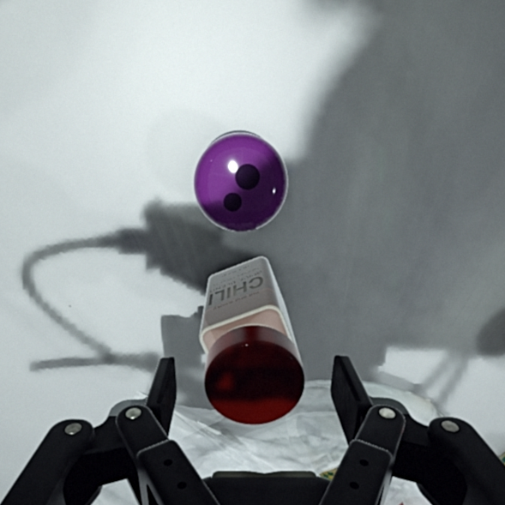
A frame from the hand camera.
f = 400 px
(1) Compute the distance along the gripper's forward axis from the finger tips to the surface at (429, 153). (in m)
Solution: 0.091
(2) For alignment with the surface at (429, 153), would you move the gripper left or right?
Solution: right
